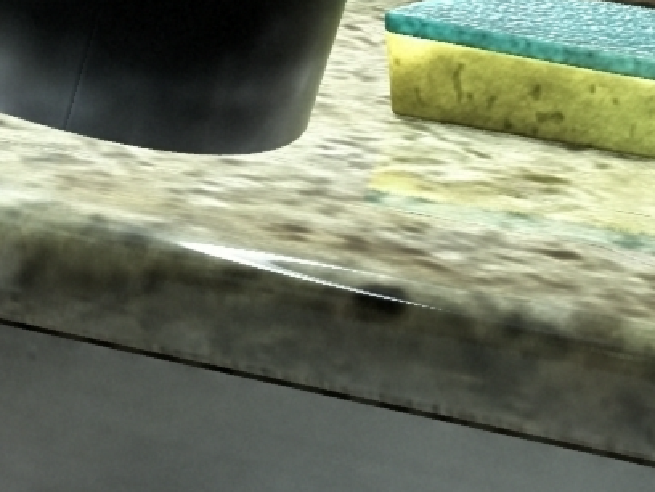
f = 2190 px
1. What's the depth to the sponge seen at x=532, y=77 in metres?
Approximately 0.425 m.
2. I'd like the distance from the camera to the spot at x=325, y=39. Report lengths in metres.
Approximately 0.259 m.
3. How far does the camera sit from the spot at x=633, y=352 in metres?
Approximately 0.292 m.
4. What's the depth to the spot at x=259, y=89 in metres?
Approximately 0.247 m.
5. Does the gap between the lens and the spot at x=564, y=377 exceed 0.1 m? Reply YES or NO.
YES.
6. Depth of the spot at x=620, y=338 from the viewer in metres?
Approximately 0.294 m.
